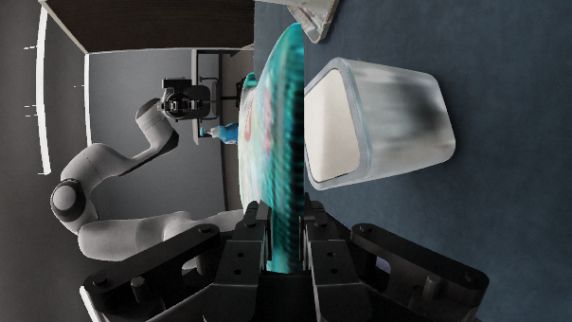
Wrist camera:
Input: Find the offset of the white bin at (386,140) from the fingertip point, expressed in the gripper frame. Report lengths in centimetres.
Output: 10 cm right, 1 cm up and 13 cm forward to get there.
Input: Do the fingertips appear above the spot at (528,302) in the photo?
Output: Yes.
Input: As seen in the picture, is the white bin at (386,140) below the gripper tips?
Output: No.
